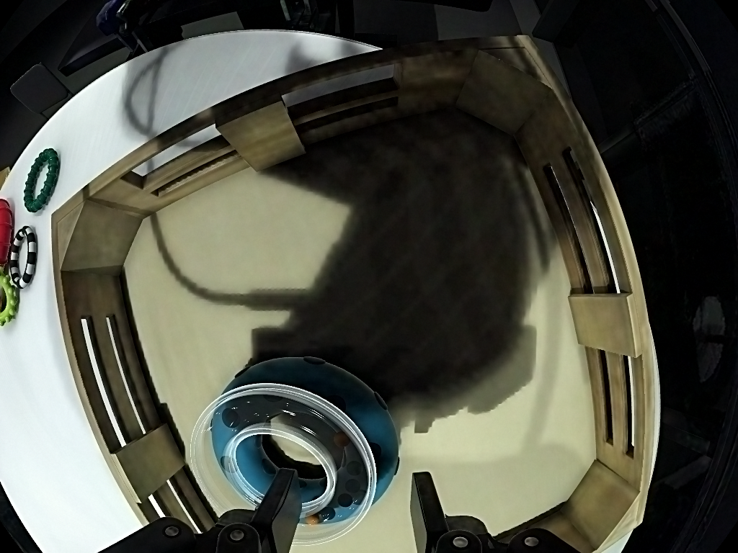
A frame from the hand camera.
**I want to know how far the dark green ring at (54, 165) is from the clear ring at (300, 423).
[a] 30.5 cm
[b] 62.1 cm
[c] 43.6 cm**
a

**Does the camera see the clear ring at (300, 423) at a greater distance than the dark green ring at (54, 165)?
[a] No
[b] Yes**
a

**Range to the spot at pixel (443, 181)?
[a] 15.5 cm
[b] 9.1 cm**
a

**If I drew a straight line from the spot at pixel (83, 217) to the spot at pixel (550, 375), how long would it be?
[a] 27.1 cm
[b] 15.5 cm
[c] 5.1 cm
[d] 8.9 cm**
a

**depth from camera for the spot at pixel (413, 299)
[a] 32.9 cm
[b] 71.5 cm
[c] 15.1 cm
[d] 155.4 cm**
c

